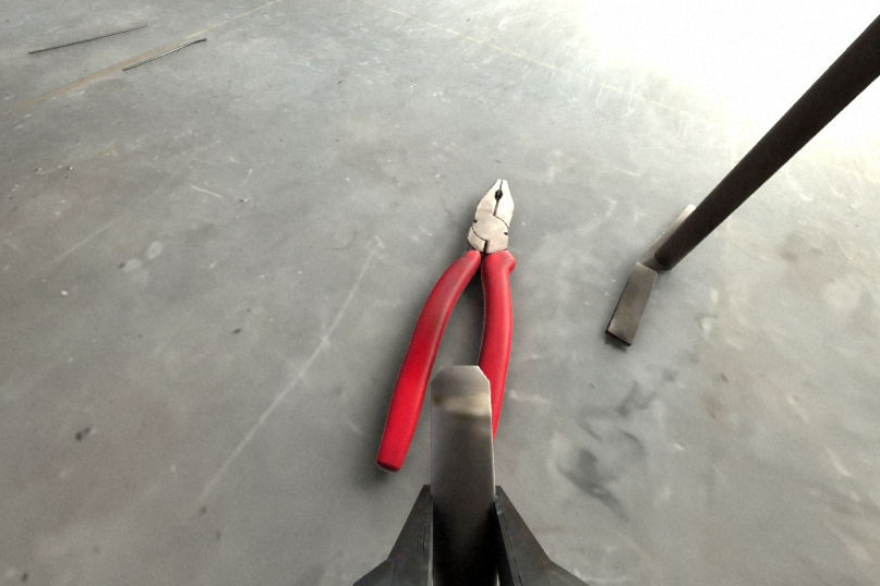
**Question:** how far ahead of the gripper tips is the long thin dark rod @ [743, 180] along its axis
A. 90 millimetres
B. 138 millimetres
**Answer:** B

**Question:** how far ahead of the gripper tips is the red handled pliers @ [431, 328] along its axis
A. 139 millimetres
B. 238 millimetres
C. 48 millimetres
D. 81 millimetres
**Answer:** A

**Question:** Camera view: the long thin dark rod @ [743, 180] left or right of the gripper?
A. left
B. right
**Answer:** B

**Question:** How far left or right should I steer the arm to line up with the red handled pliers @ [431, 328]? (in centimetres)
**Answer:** 1.2 centimetres to the left

